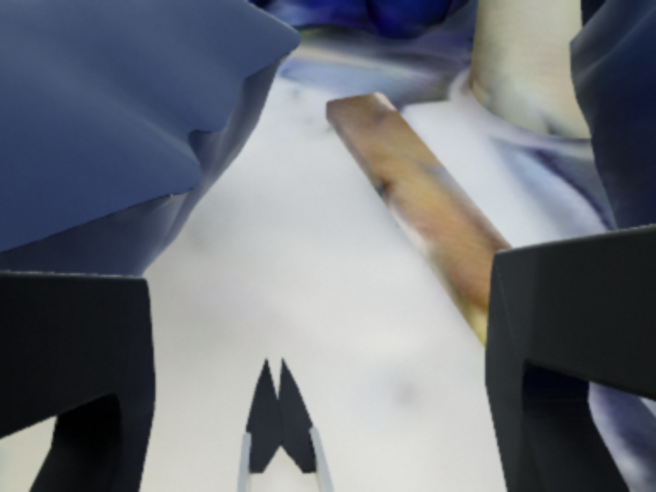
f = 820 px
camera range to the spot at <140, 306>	8 cm
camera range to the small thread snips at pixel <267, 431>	21 cm
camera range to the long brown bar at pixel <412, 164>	31 cm
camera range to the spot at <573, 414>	7 cm
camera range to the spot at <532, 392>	7 cm
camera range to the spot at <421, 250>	28 cm
